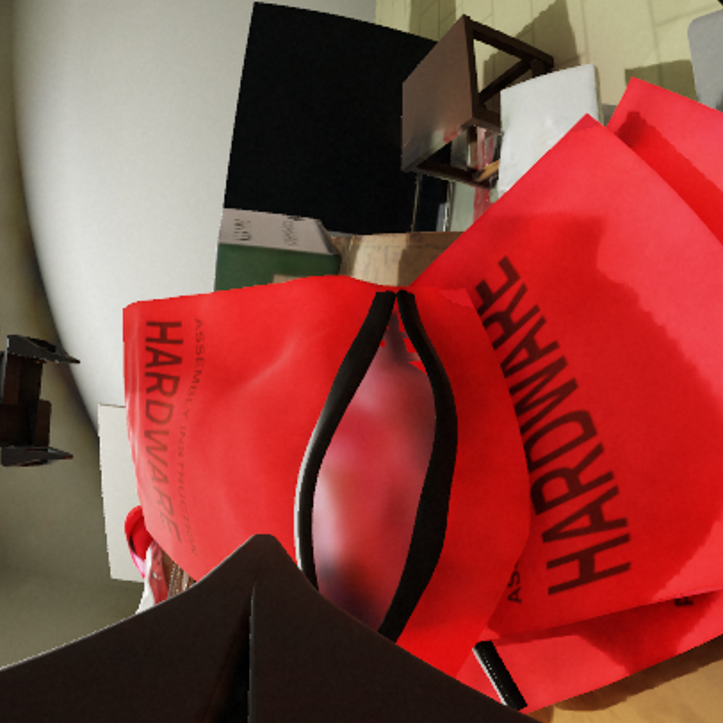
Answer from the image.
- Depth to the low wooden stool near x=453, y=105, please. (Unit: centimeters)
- About 100.5 cm.
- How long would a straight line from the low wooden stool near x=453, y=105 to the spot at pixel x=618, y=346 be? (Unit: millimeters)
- The distance is about 1150 mm.
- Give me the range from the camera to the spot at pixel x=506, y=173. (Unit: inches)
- About 29.6 in.
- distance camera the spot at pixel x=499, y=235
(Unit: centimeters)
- 12.1 cm, roughly.
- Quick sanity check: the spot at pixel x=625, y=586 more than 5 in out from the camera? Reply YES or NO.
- NO
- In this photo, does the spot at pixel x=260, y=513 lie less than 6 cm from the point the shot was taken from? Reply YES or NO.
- NO
